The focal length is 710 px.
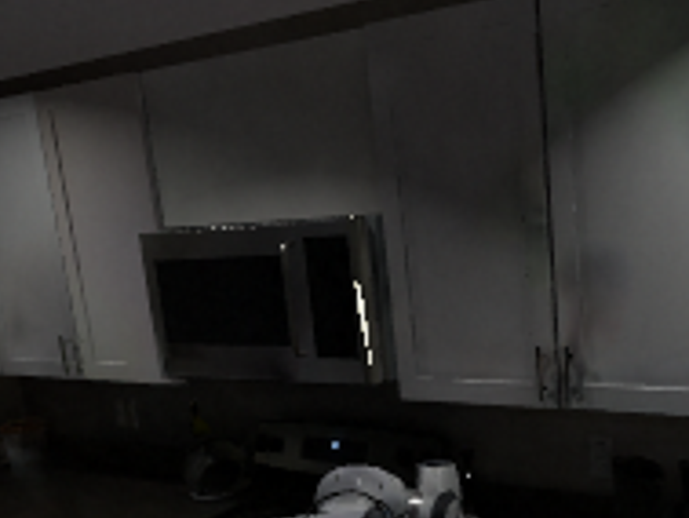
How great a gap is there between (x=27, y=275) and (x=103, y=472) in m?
0.839

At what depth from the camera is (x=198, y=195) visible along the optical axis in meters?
2.253

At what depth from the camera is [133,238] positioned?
243.7 cm

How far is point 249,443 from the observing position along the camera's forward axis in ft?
8.806

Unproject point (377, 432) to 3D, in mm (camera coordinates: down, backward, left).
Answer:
(533, -2211, -109)

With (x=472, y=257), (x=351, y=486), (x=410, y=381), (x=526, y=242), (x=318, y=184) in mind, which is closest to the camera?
(x=351, y=486)

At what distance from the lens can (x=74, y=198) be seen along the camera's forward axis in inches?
101.74

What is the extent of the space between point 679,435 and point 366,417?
3.365ft

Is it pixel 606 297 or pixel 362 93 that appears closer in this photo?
pixel 606 297

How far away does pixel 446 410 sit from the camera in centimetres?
213.6

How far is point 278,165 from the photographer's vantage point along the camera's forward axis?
2.051m

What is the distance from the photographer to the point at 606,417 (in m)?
1.804

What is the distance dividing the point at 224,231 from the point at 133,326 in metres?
0.606

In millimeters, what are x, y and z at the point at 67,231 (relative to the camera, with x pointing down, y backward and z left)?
(-69, -2612, 826)

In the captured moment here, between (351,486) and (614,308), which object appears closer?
(351,486)

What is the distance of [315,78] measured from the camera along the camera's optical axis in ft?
6.375

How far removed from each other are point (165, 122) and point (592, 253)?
52.65 inches

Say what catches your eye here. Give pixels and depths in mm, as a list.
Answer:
- cabinet door (493, 260): 1649 mm
